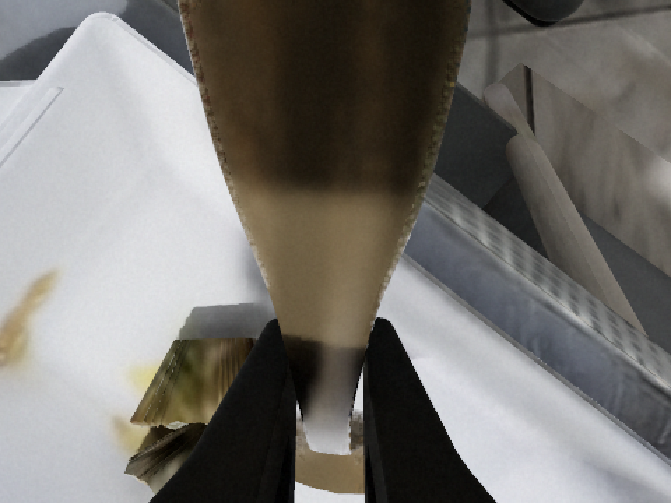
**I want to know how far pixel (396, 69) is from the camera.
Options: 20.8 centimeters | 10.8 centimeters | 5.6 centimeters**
5.6 centimeters

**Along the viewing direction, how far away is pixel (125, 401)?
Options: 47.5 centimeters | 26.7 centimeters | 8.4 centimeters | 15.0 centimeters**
26.7 centimeters

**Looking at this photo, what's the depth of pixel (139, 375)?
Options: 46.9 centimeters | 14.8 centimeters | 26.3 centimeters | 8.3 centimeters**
26.3 centimeters

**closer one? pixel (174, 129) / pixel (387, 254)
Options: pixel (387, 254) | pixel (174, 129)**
pixel (387, 254)

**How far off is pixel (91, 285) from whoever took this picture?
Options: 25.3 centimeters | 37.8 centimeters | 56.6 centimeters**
25.3 centimeters

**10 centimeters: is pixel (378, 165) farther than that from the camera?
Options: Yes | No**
No

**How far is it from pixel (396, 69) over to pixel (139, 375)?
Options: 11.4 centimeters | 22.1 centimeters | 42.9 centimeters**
22.1 centimeters

